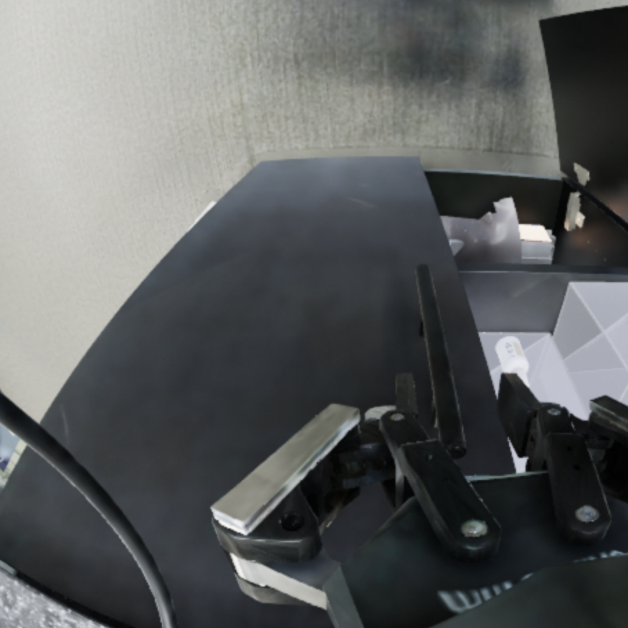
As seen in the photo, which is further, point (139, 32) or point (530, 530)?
point (139, 32)

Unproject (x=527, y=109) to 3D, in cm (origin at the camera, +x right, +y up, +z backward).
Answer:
(43.3, 43.6, -63.1)

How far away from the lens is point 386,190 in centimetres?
50.4

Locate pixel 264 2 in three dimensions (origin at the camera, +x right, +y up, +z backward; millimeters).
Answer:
(-135, 622, -593)

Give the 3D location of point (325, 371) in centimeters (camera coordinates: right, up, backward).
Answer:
(0.7, -3.6, -23.9)

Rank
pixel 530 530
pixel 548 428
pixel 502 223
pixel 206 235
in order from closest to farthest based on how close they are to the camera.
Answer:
pixel 530 530
pixel 548 428
pixel 206 235
pixel 502 223

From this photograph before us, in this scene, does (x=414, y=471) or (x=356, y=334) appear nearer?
(x=414, y=471)

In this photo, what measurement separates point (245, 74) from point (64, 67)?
0.531 metres

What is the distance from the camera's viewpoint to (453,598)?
5.2 cm

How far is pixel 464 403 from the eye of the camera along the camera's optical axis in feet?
0.667

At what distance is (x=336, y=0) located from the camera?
22.60 inches

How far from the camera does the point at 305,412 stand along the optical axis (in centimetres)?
21.4

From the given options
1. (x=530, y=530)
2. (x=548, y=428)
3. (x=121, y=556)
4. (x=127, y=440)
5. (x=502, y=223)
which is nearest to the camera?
(x=530, y=530)

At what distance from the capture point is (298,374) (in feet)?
0.788

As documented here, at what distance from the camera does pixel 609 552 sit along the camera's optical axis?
5.0 cm

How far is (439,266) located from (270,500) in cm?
29.0

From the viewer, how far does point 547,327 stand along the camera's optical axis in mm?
390

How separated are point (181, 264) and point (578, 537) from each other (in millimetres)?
389

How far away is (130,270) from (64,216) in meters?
0.281

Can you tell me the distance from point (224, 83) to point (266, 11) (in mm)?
178

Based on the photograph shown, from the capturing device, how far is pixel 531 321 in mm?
389

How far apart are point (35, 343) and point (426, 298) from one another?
1.739 meters

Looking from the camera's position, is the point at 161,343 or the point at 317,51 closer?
the point at 161,343
